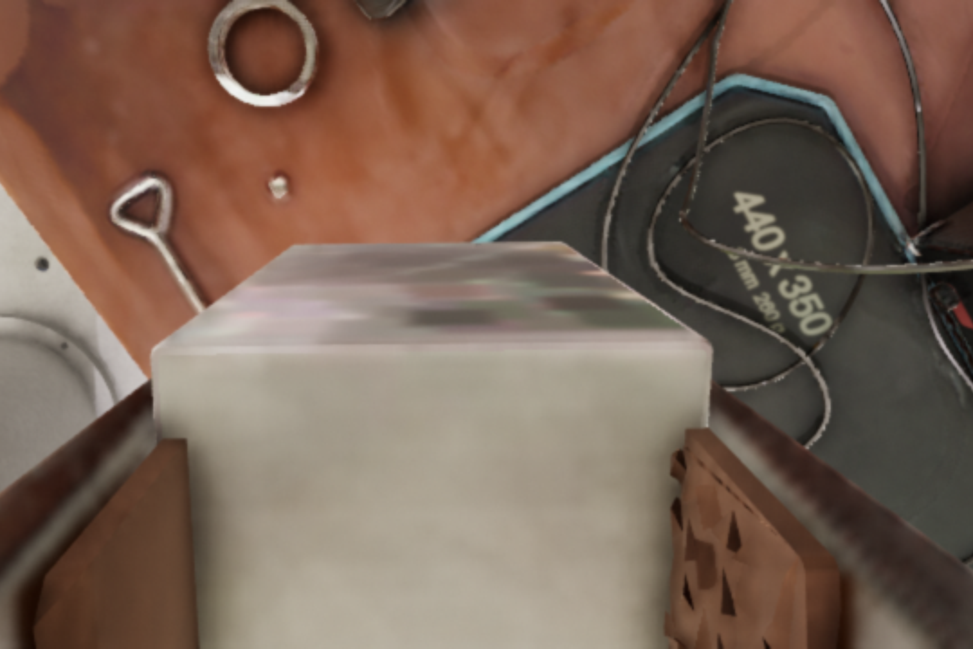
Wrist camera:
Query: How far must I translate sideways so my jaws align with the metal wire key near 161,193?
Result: 11.5 centimeters left to line up with the metal wire key near 161,193.
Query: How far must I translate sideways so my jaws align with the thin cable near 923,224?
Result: 21.5 centimeters right to line up with the thin cable near 923,224.
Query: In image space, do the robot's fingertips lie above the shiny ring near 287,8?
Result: No.
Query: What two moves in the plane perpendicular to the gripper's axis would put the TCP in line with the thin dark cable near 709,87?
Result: The alignment correction needed for the thin dark cable near 709,87 in the gripper's frame is 11.6 centimeters right and 5.5 centimeters up.
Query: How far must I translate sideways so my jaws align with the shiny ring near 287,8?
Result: 5.6 centimeters left to line up with the shiny ring.
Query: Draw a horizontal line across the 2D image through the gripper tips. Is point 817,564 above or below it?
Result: Point 817,564 appears below the gripper tips in the 2D image.
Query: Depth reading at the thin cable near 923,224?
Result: It's roughly 37.8 centimeters from the lens.
